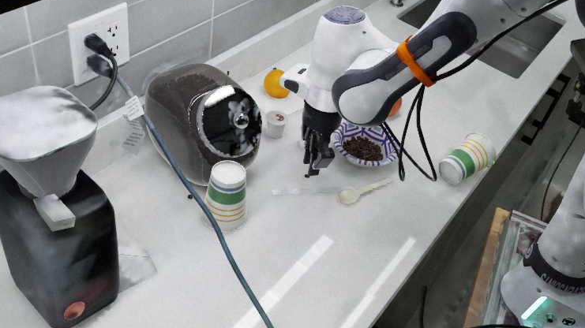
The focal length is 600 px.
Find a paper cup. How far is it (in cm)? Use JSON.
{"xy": [466, 153], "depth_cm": 131.7}
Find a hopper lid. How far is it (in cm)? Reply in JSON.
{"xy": [49, 124], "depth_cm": 72.8}
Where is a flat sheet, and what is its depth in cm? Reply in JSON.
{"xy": [133, 270], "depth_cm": 101.3}
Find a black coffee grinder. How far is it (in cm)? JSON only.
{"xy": [54, 236], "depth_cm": 77.9}
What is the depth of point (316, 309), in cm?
103.7
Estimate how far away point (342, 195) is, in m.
1.237
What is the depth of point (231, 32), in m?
1.318
